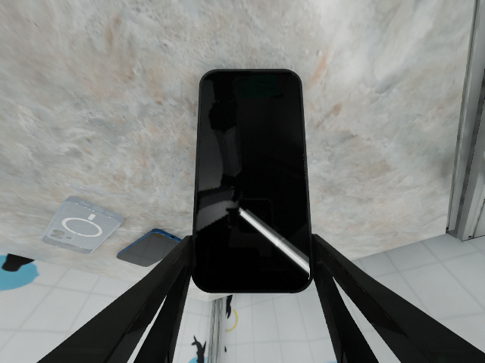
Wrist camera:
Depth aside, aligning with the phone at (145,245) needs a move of 18.9 cm to the left and 16.6 cm down.
